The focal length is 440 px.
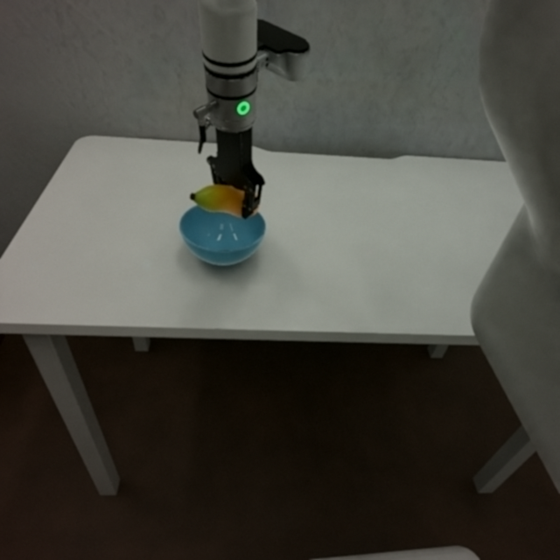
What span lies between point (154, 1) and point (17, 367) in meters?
1.18

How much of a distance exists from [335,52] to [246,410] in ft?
3.41

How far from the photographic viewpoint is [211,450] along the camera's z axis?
1.30 m

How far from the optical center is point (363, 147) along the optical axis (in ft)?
3.75

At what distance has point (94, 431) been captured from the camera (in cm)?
98.1

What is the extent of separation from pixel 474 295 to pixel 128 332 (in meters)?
0.52

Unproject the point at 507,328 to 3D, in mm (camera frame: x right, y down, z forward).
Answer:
(140, 30, 272)

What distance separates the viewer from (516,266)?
0.26 metres

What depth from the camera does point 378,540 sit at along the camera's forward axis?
116.7 cm

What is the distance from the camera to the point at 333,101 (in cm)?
105.6

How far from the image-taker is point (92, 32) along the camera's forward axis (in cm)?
93.7

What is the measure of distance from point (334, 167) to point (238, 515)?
0.94 meters

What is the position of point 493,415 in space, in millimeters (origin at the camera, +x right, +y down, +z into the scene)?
(713, 450, 1475)

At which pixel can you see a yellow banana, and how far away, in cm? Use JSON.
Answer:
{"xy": [231, 200], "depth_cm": 61.2}

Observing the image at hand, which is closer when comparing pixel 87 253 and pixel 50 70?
pixel 87 253

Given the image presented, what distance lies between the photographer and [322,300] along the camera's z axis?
737 mm

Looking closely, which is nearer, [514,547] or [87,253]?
[87,253]
